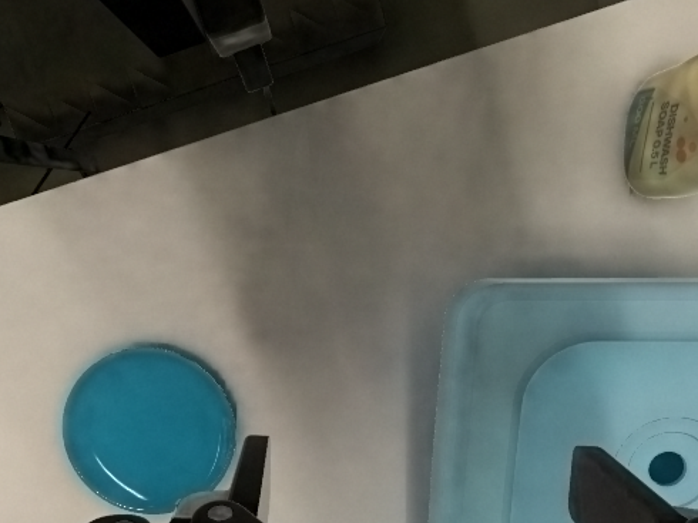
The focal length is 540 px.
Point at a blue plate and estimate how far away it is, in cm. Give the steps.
Pixel: (141, 431)
Edge pixels: (74, 469), (222, 389)
Apparent span = √((222 − 74)² + (469 − 389)²) = 168 px
Real span ≈ 9.8 cm
Depth = focal length × real span / apparent span = 540 × 9.8 / 168 = 31.5 cm
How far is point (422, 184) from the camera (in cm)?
28.9
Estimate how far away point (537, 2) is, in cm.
88.5
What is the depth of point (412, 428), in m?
0.308
